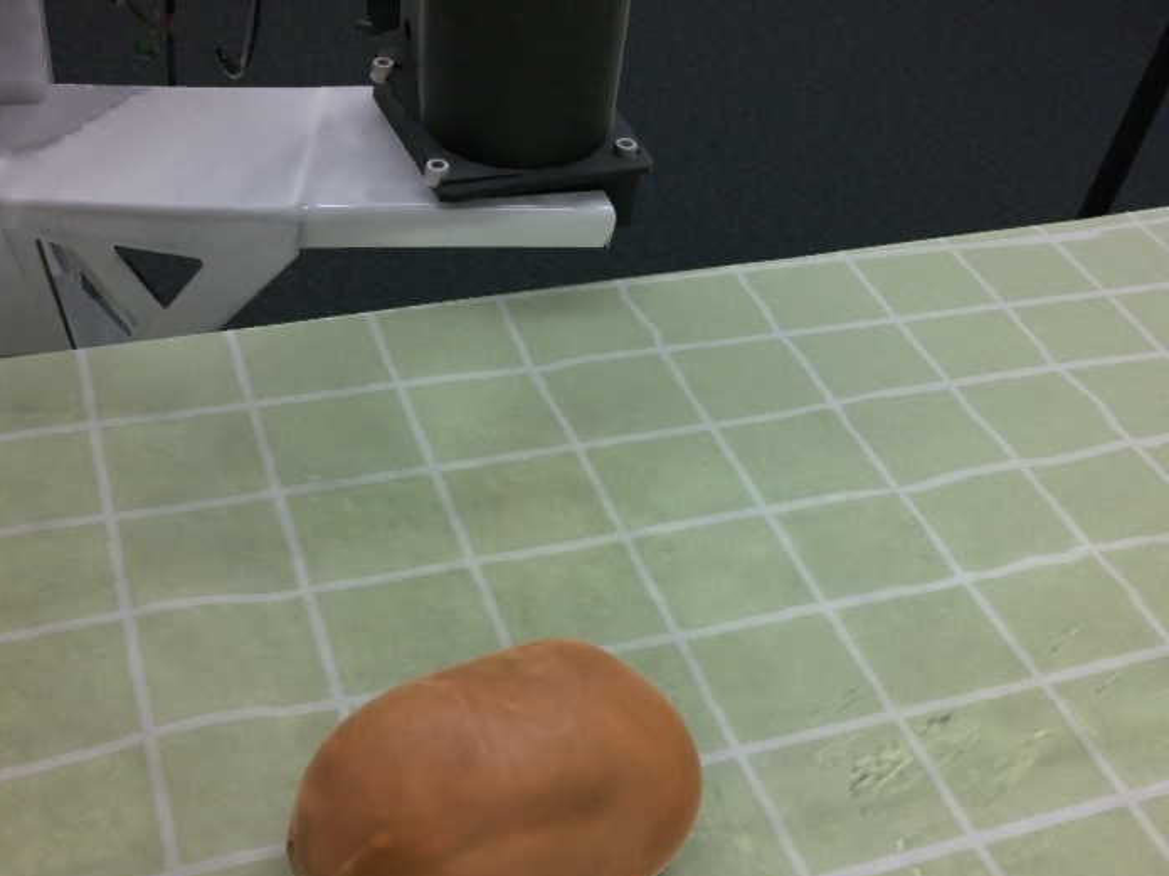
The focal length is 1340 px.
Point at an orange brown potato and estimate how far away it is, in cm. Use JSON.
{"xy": [436, 762], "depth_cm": 26.2}
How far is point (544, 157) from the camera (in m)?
0.464
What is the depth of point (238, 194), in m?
0.485
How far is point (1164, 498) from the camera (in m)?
0.439
